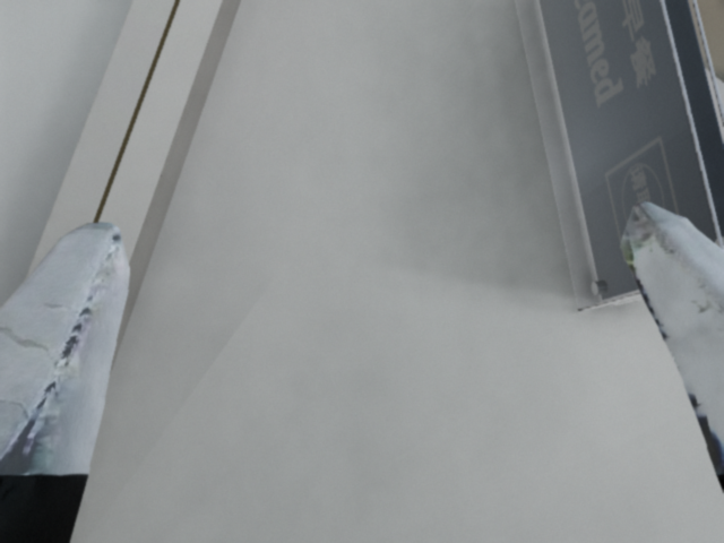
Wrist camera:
Along the gripper's pointing direction, the spot at <203, 394> lies ahead of the fingertips by 8 centimetres.
To reach the spot at <203, 394>, the hand has to go left.
Measured at the fingertips, my distance to the spot at <385, 96> is 19 centimetres.
Distance from the fingertips to the spot at <480, 236>: 18 centimetres.
